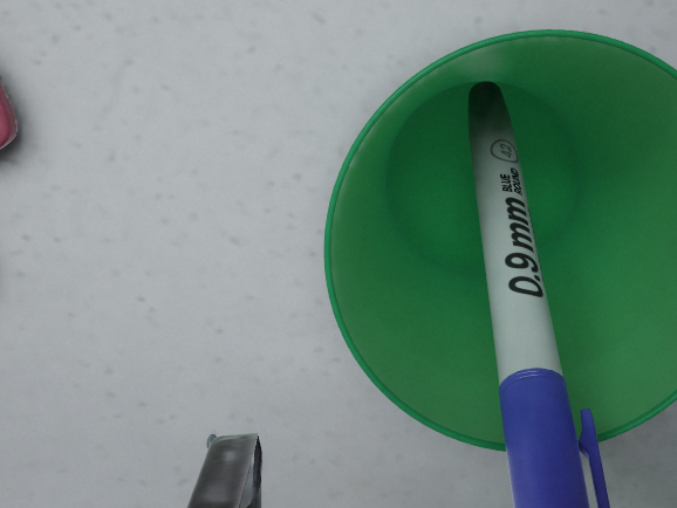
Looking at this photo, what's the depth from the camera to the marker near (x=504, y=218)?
approx. 20.4 centimeters
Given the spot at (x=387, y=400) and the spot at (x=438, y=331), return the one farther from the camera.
the spot at (x=387, y=400)
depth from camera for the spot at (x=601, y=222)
approx. 23.4 centimeters
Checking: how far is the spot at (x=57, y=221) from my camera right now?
approx. 25.4 centimeters
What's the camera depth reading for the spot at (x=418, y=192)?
approx. 24.9 centimeters
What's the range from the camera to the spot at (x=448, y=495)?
approx. 27.2 centimeters
